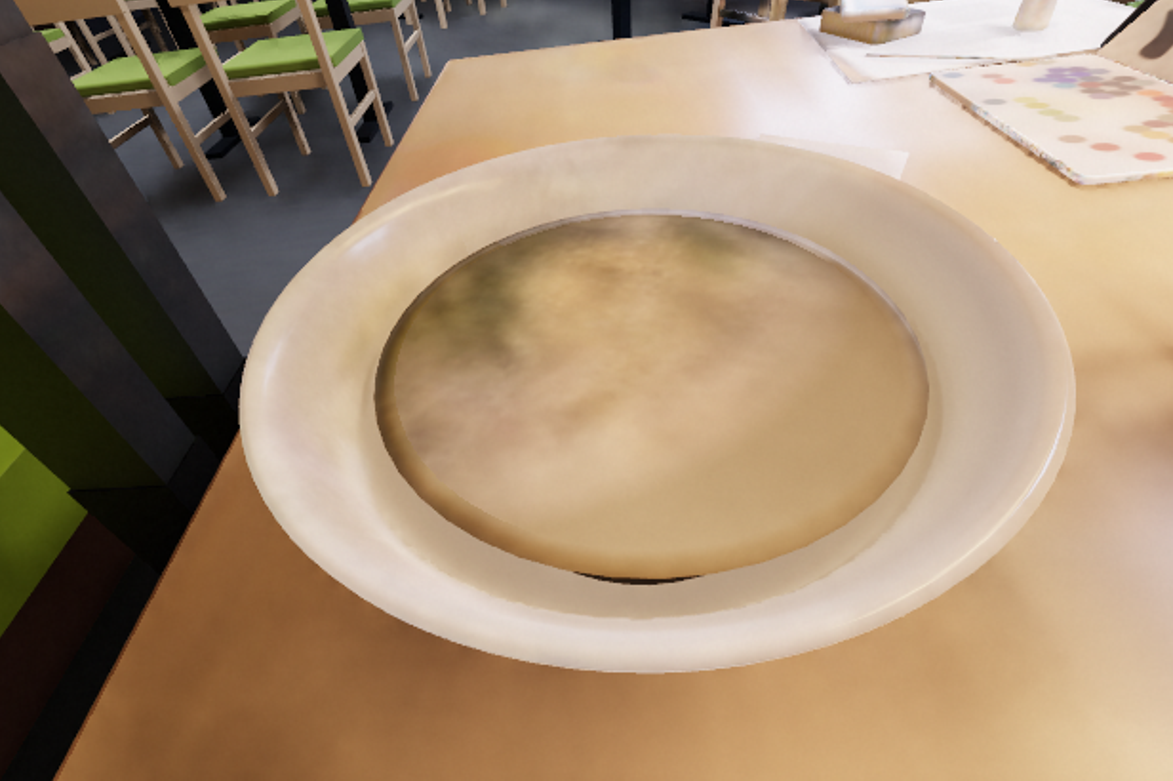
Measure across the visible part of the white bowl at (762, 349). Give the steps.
Actual size ≈ 17.5 cm
Edge pixels: (239, 402), (1075, 402)
Size in pixels = 1075 - 239 = 836 px
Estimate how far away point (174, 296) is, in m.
0.448
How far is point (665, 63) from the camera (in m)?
0.595
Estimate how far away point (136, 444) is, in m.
0.402
